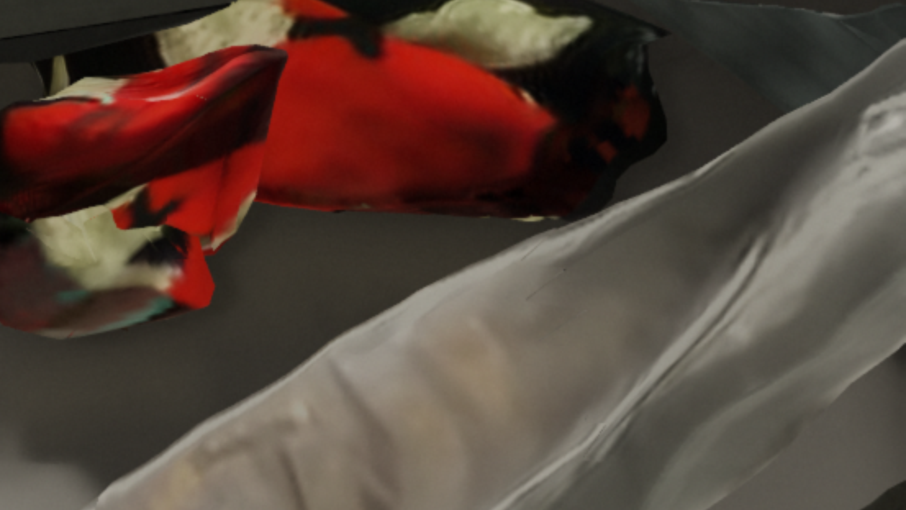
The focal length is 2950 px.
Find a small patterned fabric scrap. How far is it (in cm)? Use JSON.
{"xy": [40, 214], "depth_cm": 40.4}
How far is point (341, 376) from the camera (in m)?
0.252
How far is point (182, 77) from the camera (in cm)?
42.1
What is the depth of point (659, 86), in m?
0.475
